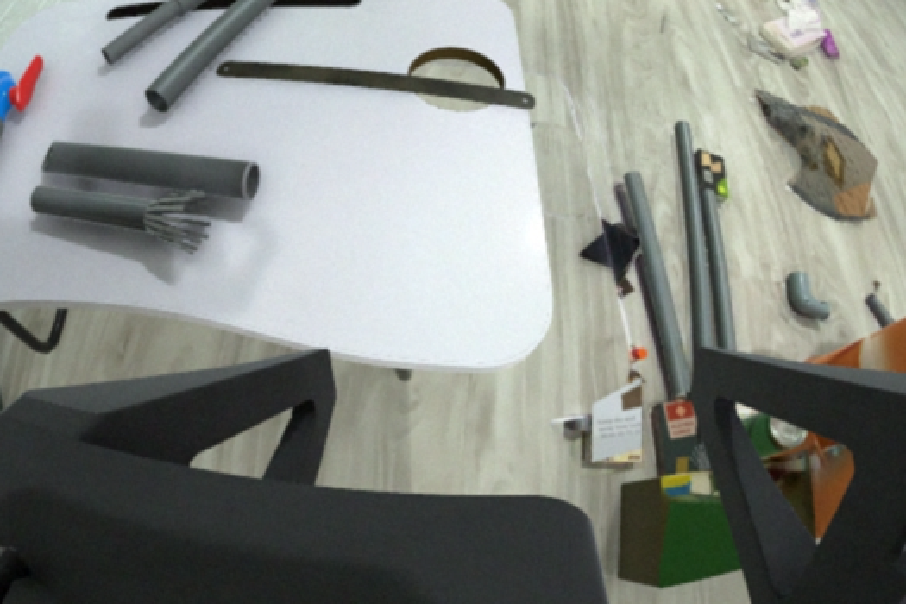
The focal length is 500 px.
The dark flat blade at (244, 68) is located 16.0 in from the end effector's fingertips.
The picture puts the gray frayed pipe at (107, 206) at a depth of 10.9 in.
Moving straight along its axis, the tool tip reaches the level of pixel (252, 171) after 9.1 in.
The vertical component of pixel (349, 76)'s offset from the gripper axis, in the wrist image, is 3.4 in up.
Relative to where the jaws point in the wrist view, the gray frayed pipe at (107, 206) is 0.5 in up.
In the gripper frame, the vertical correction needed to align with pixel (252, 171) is 0.8 in up.
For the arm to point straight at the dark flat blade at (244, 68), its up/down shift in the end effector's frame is 4.1 in up.
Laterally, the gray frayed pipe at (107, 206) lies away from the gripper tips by 10.8 in left.
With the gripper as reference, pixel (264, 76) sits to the left.
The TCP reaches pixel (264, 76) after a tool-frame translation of 8.1 in left, 3.7 in up and 12.4 in forward.
